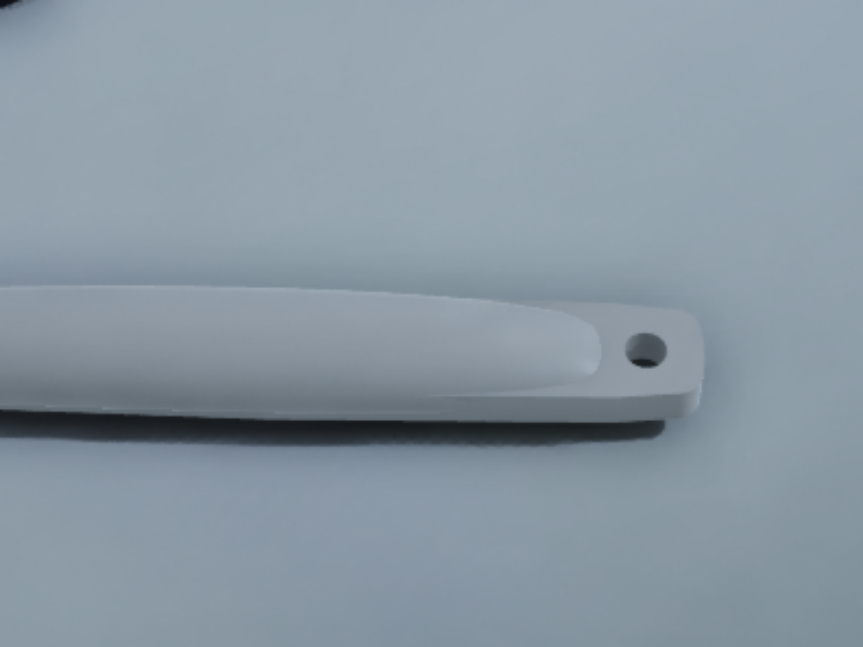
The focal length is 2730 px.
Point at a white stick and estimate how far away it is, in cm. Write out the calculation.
Pixel: (173, 356)
Endpoints: (161, 416), (164, 285)
Size in pixels = √((164 − 161)² + (416 − 285)²) = 131 px
True size ≈ 1.2 cm
Distance from the camera = focal length × true size ÷ size in pixels = 2730 × 1.2 ÷ 131 = 25.0 cm
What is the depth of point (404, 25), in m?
0.28
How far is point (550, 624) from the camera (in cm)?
23.8
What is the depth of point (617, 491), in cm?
24.7
